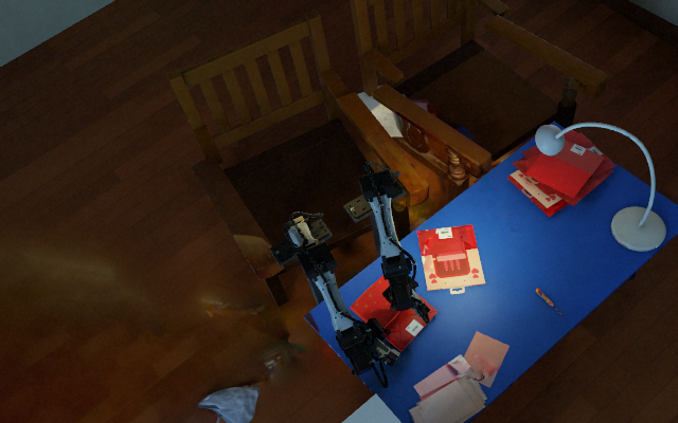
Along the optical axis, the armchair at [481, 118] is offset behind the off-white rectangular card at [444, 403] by 0.90 metres.
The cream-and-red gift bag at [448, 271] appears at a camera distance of 2.26 metres.
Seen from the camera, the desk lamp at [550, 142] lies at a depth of 1.99 metres.
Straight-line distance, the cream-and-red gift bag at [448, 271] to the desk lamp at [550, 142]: 0.55 metres.
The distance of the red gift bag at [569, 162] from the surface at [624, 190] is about 0.21 metres.
